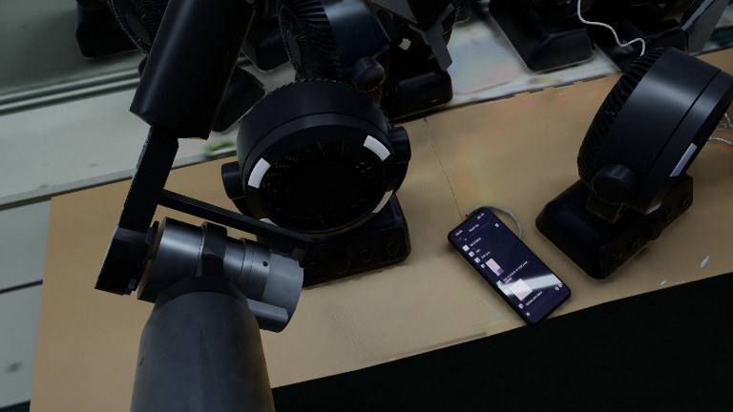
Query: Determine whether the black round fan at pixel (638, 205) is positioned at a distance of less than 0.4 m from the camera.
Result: no
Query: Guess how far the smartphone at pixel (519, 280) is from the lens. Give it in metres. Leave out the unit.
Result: 0.725
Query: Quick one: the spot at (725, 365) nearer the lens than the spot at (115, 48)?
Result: no
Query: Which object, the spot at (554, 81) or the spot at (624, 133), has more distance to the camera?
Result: spot at (554, 81)
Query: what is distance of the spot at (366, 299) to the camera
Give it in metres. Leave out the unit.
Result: 0.740
